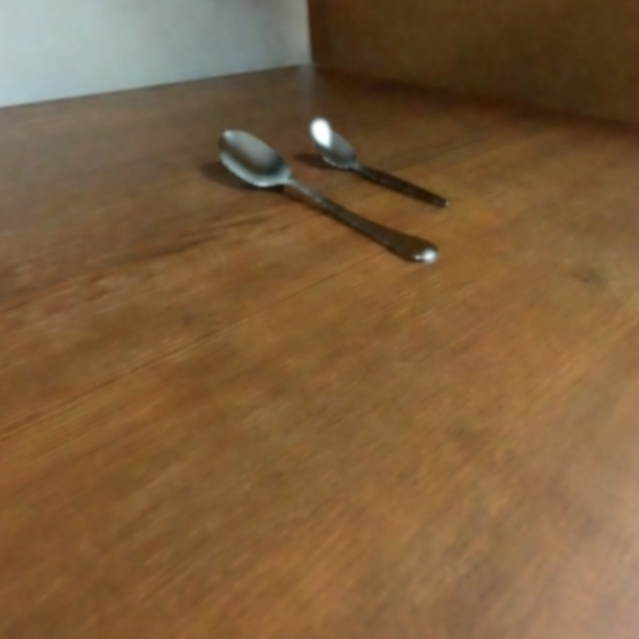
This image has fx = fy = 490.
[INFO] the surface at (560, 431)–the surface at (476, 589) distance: 5.9 centimeters
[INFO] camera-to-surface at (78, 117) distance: 48.9 centimeters
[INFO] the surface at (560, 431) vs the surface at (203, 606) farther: the surface at (560, 431)
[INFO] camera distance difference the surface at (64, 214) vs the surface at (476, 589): 18.3 centimeters
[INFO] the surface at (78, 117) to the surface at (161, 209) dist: 26.4 centimeters
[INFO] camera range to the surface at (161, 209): 30.7 centimeters
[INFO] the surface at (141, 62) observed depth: 59.0 centimeters
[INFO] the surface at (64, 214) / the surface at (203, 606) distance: 25.5 centimeters
